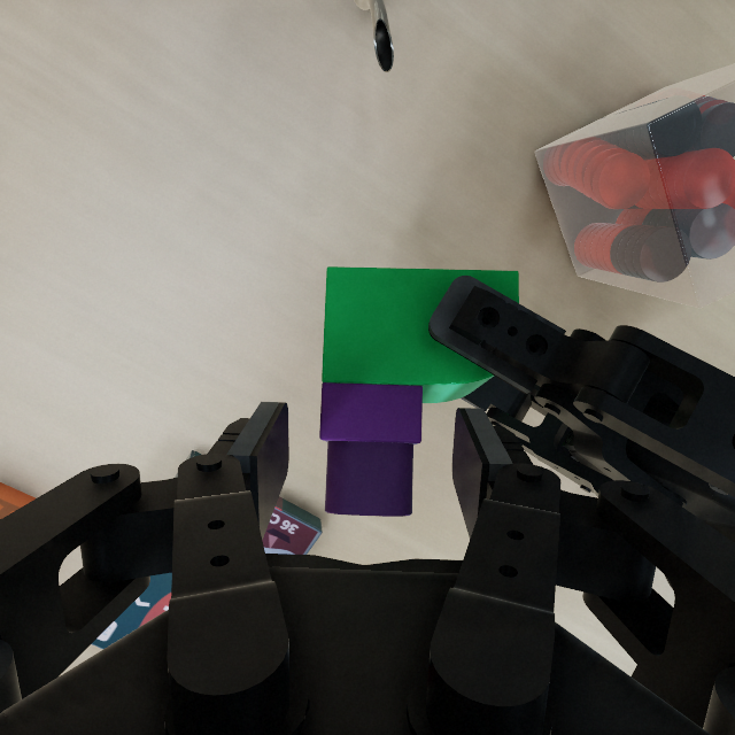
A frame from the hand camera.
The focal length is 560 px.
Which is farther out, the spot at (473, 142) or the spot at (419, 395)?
the spot at (473, 142)

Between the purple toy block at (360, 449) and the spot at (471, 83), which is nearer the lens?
the purple toy block at (360, 449)

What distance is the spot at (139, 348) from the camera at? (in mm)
332 millimeters

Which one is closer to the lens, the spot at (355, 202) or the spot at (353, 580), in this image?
the spot at (353, 580)

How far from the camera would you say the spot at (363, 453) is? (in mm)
174 millimeters

